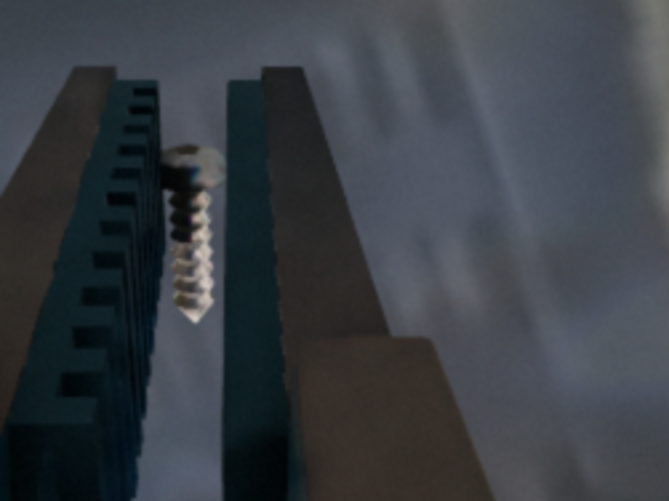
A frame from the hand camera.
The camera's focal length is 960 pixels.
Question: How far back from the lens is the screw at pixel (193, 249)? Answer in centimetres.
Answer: ~8.8 centimetres

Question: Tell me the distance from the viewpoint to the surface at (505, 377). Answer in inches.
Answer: ~4.3 inches

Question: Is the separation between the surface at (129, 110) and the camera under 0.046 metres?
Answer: no

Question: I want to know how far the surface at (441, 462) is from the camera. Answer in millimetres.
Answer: ~33 millimetres

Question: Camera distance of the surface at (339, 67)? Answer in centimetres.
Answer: ~10.9 centimetres

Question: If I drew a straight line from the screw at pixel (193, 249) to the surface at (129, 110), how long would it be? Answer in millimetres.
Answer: ~16 millimetres

